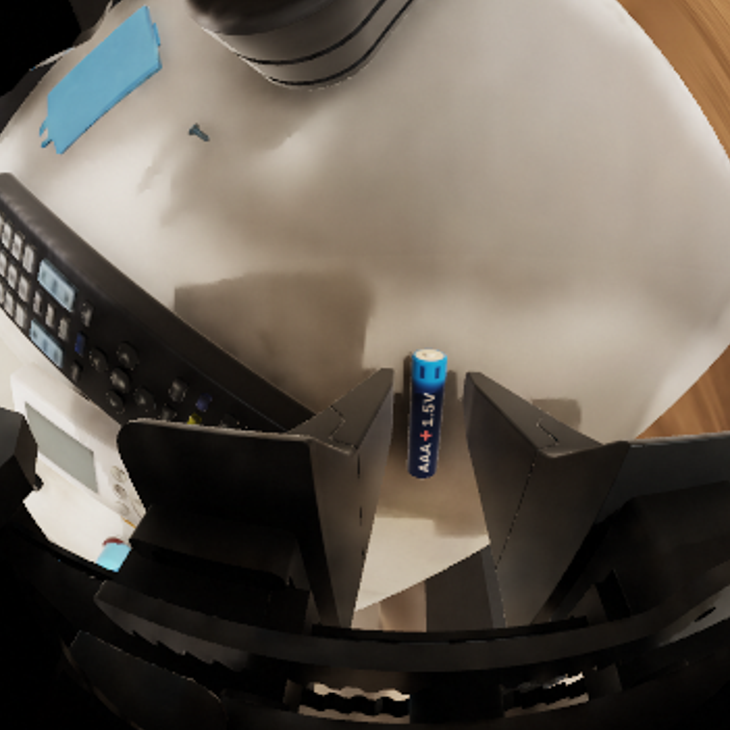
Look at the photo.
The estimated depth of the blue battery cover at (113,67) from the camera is 8 centimetres.
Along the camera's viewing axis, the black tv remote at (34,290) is 10 centimetres out.
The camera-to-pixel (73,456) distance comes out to 14 centimetres.
